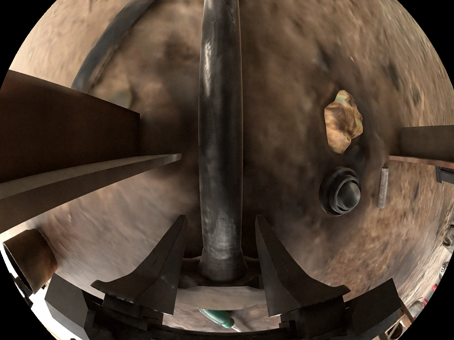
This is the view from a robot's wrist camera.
1. left/right distance from the fingertips to the flat steel bar
Round it.
Left: 0.09 metres
2. What's the forward offset of the flat steel bar from the fingertips along the tool axis? Round it.
~0.07 metres
3. gripper pushed 0.05 metres where it points... still short of pixel (x=104, y=71)?
Yes
4. From the TCP, which is closer: pixel (x=218, y=125) or pixel (x=185, y=99)?
Pixel (x=218, y=125)
